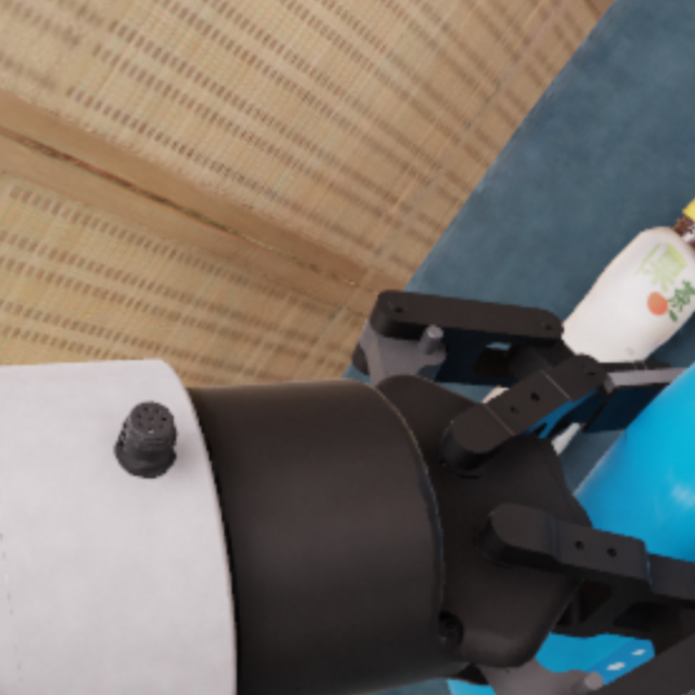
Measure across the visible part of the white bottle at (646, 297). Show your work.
True size ~ 6.3 cm
Edges: (612, 263), (678, 329)
Size in pixels = sqrt((678 - 612)**2 + (329 - 263)**2) = 93 px
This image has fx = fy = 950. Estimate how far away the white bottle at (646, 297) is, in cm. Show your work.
Depth = focal length * true size / size in pixels = 950 * 6.3 / 93 = 64.4 cm
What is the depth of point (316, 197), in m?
1.00
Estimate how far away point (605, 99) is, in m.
0.71
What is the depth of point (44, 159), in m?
0.70
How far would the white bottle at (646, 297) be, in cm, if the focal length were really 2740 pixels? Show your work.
Depth = focal length * true size / size in pixels = 2740 * 6.3 / 93 = 185.6 cm
